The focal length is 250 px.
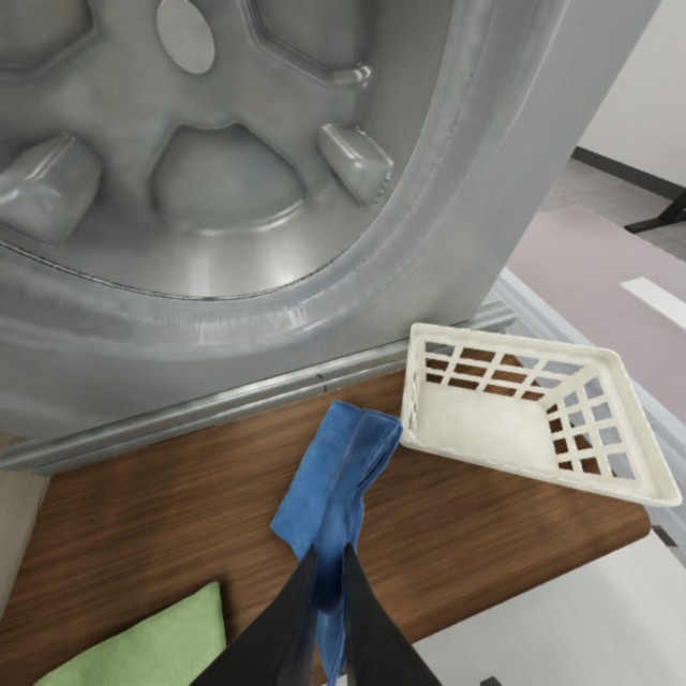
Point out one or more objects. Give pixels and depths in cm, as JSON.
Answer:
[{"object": "washing machine", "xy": [54, 372], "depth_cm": 13.9}, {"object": "cream plastic basket", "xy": [497, 437], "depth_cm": 20.9}]

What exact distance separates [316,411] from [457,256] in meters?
0.17

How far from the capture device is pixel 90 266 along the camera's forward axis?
5.59 inches

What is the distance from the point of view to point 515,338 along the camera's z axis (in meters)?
0.19

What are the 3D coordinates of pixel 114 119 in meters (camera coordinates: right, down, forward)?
(-0.133, -0.130, 0.145)

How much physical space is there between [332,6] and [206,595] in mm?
363

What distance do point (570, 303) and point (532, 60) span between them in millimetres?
514

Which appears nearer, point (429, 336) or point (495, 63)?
point (495, 63)

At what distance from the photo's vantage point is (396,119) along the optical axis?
15.1cm

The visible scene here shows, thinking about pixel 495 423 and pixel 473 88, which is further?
pixel 495 423

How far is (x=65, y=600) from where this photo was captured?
0.16 m

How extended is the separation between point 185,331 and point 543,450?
0.947 ft

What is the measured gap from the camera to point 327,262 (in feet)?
0.59

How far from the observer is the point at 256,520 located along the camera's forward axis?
185mm

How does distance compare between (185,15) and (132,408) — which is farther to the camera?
(132,408)

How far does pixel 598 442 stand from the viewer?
17.2cm

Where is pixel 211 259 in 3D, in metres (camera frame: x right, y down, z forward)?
(-0.104, -0.066, 0.196)

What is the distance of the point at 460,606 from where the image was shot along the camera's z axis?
0.15 m
